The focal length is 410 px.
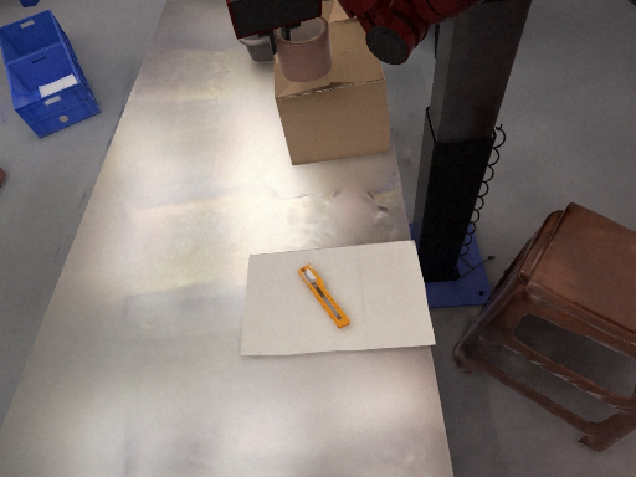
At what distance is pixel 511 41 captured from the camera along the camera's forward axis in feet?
2.897

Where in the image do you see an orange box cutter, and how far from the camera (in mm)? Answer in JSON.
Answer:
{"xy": [314, 280], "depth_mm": 839}

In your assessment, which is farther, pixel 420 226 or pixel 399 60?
pixel 420 226

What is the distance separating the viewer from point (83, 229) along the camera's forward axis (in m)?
1.022

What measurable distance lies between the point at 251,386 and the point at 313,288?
0.715 ft

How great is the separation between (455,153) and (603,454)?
108.6 centimetres

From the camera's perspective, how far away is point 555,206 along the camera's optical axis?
1.873m

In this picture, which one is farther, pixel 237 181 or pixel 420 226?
pixel 420 226

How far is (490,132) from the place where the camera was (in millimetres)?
1090

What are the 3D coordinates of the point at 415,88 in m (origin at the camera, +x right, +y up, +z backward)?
(0.581, 0.892, -2.460)

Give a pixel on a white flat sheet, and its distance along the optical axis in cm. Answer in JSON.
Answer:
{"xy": [282, 302], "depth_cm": 83.7}

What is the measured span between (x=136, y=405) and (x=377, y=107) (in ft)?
2.561

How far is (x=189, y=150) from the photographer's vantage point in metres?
1.139

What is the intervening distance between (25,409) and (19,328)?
1333 mm

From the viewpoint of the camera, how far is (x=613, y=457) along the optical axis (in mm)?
1315

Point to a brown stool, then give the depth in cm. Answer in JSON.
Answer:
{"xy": [554, 283], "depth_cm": 97.9}

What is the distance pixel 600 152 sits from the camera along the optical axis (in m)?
2.019

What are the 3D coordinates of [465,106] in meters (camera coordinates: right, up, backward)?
(0.363, 0.327, -1.019)

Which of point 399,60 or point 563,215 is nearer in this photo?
point 399,60

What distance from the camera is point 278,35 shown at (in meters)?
0.747
